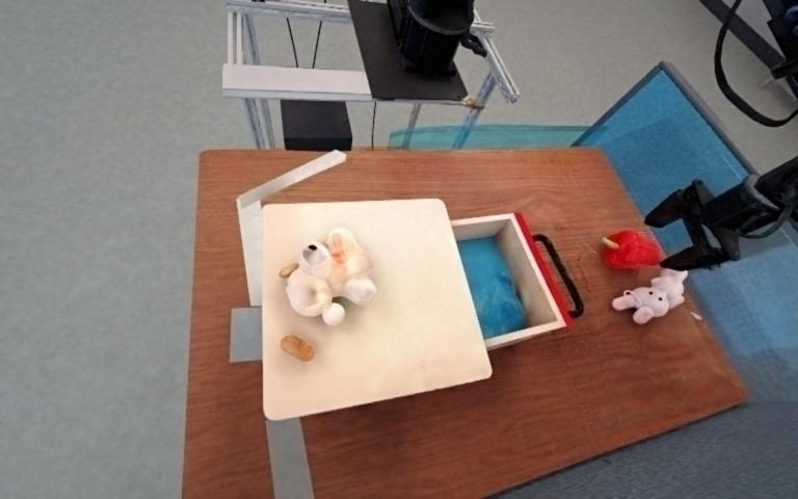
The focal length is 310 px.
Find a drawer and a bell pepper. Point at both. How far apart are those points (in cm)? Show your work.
Drawer: at (527, 270), depth ≈ 29.7 cm
Bell pepper: at (638, 250), depth ≈ 38.6 cm
Gap in the image plane ≈ 17.4 cm
Depth gap = 38.6 - 29.7 = 8.9 cm
Total distance = √(gap in the image plane² + depth gap²) = √(17.4² + 8.9²) = 19.5 cm
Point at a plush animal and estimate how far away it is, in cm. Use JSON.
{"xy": [673, 289], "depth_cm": 39.3}
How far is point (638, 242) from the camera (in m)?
0.388
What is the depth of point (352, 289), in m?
0.200
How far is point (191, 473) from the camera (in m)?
0.241
